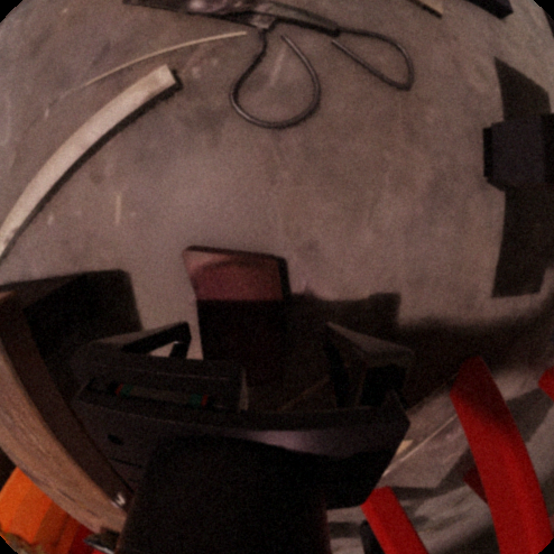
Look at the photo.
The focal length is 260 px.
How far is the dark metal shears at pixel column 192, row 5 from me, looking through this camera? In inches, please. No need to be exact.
Maybe 4 inches.

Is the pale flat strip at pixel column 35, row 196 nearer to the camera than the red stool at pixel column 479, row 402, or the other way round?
I'd say the pale flat strip.

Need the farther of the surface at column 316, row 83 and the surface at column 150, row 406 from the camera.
The more distant is the surface at column 316, row 83.

